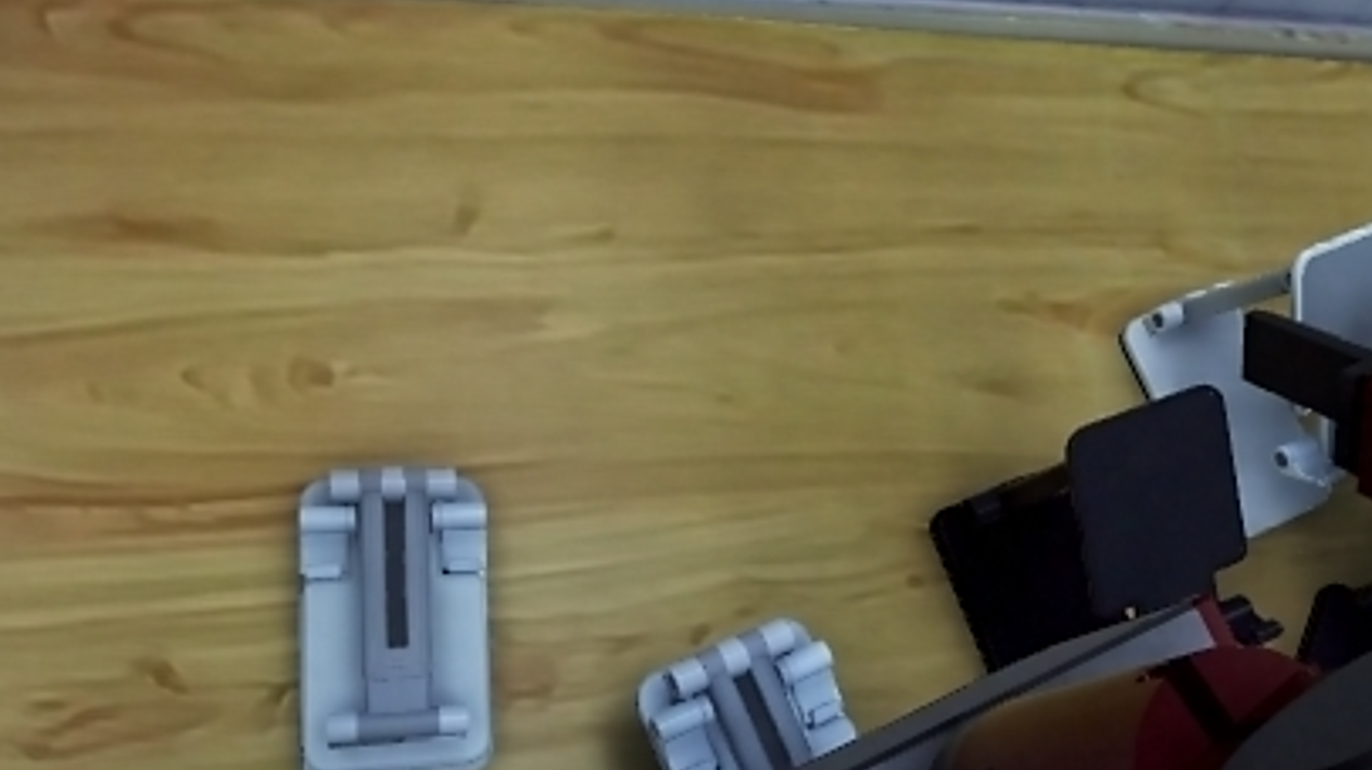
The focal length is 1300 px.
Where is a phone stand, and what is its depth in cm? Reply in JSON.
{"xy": [417, 666], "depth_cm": 45.5}
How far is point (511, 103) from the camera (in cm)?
55.0
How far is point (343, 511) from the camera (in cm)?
46.6
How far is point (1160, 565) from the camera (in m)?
0.457
